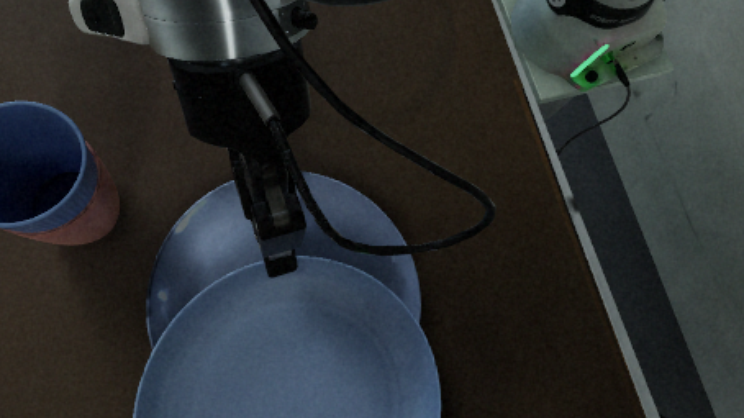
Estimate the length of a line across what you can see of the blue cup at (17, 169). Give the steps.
Actual span ≈ 8.5 cm
Edges: (17, 102), (17, 230)
Span in the image = 230 - 102 = 128 px
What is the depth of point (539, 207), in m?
0.581
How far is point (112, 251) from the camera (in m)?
0.488
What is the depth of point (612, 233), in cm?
142.2
